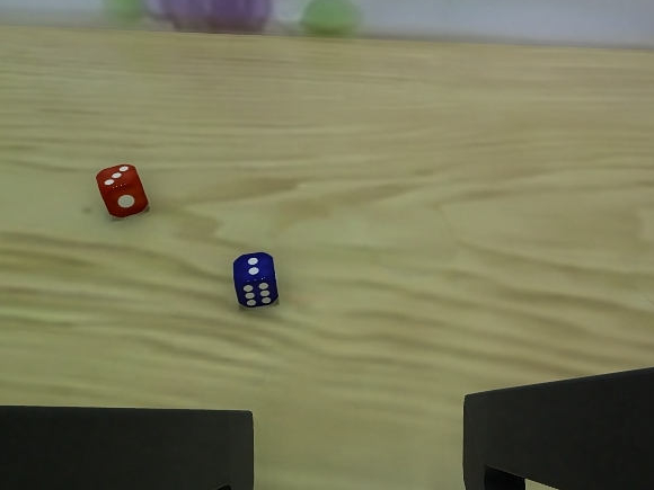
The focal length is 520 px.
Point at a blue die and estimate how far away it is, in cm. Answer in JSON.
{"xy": [253, 279], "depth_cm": 15.0}
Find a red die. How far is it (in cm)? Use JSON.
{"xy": [122, 185], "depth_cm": 18.1}
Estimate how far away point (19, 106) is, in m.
0.248
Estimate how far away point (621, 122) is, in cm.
23.7
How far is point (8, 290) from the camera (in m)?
0.163
